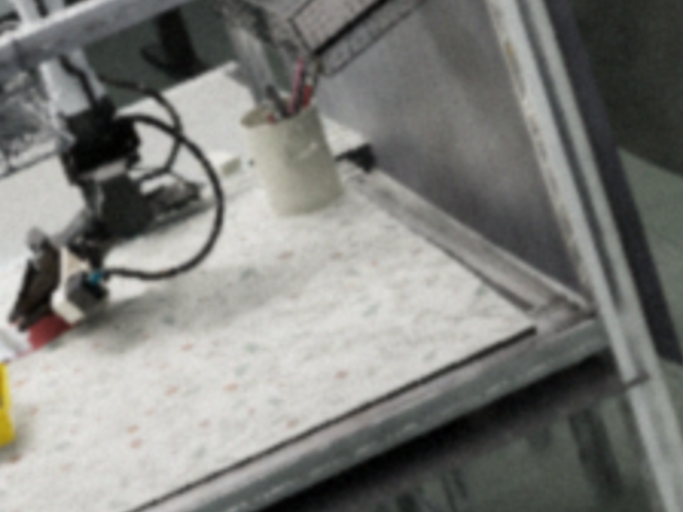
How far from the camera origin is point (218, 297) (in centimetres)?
286.8

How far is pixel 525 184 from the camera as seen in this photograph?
2.685 meters

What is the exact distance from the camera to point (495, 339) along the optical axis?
252.1 cm

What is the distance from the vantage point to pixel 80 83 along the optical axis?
9.491 feet

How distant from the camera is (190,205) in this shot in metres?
3.196

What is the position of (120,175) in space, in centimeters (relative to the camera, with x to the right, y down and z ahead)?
(-23.9, -8.8, 283.2)

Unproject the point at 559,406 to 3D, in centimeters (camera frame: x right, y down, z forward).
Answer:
(20.9, 14.5, 253.4)

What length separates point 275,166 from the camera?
299.7 cm

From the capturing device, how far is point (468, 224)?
9.644ft

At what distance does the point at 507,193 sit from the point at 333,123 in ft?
1.913

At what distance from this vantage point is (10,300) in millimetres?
3077

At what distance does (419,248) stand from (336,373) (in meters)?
0.279

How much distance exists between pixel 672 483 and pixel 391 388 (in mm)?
311

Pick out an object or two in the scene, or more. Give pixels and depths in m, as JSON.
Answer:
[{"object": "pen cup", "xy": [294, 166], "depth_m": 2.995}]
